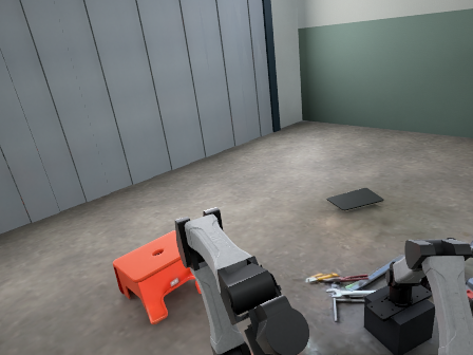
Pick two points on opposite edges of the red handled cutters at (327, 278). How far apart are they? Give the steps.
True span ≈ 18.5 cm
Opposite edges: (309, 278), (358, 280)
Span in pixels = sqrt((358 - 309)^2 + (280 - 278)^2) = 49 px
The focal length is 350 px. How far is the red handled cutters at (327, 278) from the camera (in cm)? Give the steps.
Distance from the camera = focal length * true span / span in pixels = 350 * 18.5 / 49 = 132.1 cm
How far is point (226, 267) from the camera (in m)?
0.552
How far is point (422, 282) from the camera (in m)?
1.283
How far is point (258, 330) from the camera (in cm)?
46.9
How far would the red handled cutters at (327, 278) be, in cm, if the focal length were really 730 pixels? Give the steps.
Distance from the camera = focal length * true span / span in pixels = 730 * 18.5 / 49 = 275.6 cm
